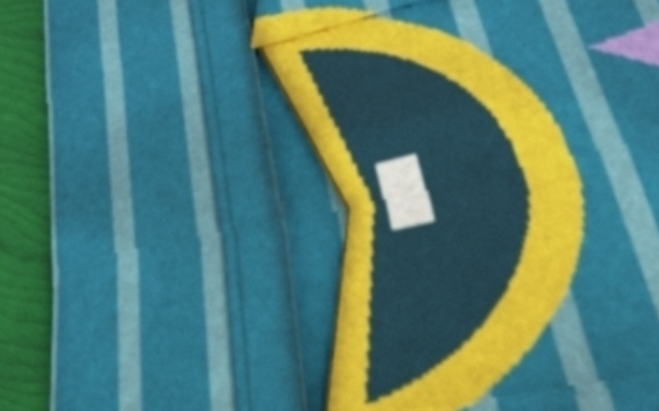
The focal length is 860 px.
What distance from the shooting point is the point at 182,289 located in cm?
24.4

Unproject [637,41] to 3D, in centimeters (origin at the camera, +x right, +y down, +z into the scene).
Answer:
(9.0, -4.7, 26.3)

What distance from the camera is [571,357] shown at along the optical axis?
214mm

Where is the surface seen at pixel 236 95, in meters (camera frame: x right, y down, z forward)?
(-0.030, -0.035, 0.276)

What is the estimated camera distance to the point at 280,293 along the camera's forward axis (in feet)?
0.78

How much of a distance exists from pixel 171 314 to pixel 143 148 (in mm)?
60

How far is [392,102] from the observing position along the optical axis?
0.873 feet

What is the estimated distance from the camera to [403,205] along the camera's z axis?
9.73 inches

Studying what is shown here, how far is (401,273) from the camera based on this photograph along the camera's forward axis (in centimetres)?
23.5

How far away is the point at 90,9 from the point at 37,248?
0.09 m

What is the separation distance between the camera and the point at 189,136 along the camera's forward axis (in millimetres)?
271

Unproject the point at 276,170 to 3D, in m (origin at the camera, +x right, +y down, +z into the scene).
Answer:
(-0.017, -0.010, 0.266)

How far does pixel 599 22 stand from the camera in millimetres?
268

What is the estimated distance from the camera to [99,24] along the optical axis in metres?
0.30
